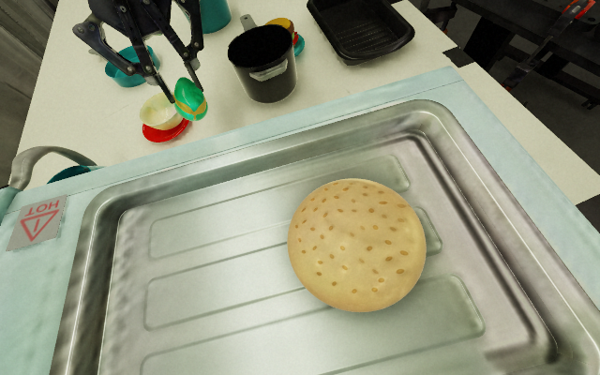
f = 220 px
Prompt: How far does the black pot at (265,84) sit from the toy corn at (194,103)? (Unit: meters) A rough figure will do. Tell me briefly.
Response: About 0.14 m apart.

Prompt: Of the two, the light blue toaster oven at (45,255) and the toy corn at (194,103), which one is farther back? Tell me briefly.
Response: The toy corn, I'd say.

Prompt: Depth of the black pot at (265,84) from the viewer? (Unit: meters) A rough figure will do. Tell me briefly.
Response: 0.38 m or so.

